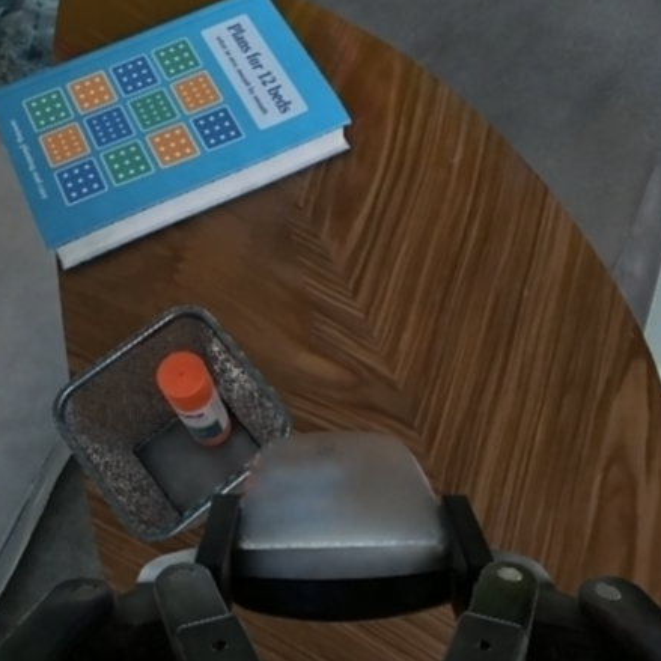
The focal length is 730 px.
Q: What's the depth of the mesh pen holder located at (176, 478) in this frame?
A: 47.1 cm
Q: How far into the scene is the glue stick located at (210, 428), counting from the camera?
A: 44.4 cm
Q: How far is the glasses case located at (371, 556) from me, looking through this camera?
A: 17.1 cm
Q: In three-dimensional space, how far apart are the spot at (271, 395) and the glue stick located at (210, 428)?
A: 8.2 cm
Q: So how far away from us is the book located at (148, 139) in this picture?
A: 53.3 cm
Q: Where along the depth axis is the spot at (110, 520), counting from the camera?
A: 46.3 cm
